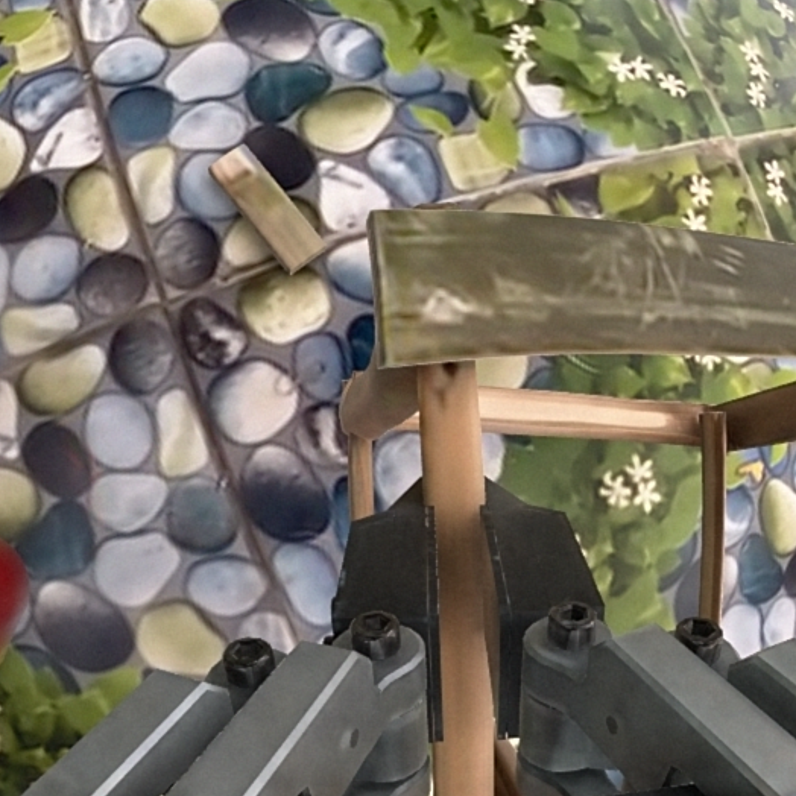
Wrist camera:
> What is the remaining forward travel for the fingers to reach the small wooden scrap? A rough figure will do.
25 cm.
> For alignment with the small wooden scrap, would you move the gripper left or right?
Left.
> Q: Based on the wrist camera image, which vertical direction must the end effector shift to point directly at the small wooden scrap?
Up.
